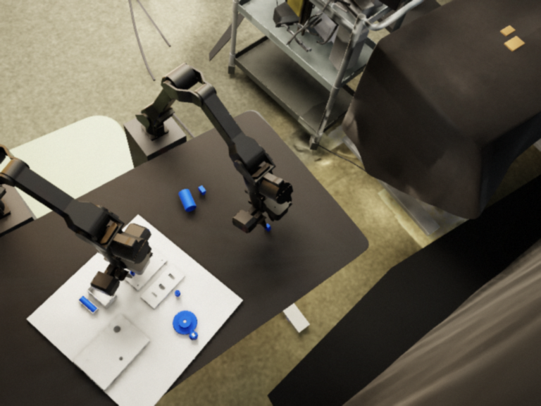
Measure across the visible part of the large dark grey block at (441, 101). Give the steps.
True size ≈ 84.6 cm
Edge pixels: (441, 6), (441, 209)
Apparent size = 209 - 6 = 203 px
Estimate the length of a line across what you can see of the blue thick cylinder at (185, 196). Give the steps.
True size ≈ 6.6 cm
Edge pixels: (182, 189), (191, 210)
Apparent size = √((191 - 182)² + (210 - 189)²) = 23 px
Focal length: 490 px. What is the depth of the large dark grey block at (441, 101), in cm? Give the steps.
Distance = focal length × true size / apparent size = 490 × 84.6 / 203 = 204.2 cm
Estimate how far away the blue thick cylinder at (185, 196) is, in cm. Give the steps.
Distance = focal length × true size / apparent size = 490 × 6.6 / 23 = 140.6 cm
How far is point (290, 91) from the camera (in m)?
2.579
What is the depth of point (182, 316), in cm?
123.8
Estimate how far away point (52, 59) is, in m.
2.631
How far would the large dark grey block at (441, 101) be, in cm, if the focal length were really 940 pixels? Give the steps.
Distance = focal length × true size / apparent size = 940 × 84.6 / 203 = 391.7 cm
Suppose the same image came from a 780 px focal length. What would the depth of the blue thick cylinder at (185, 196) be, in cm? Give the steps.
Distance = focal length × true size / apparent size = 780 × 6.6 / 23 = 223.8 cm
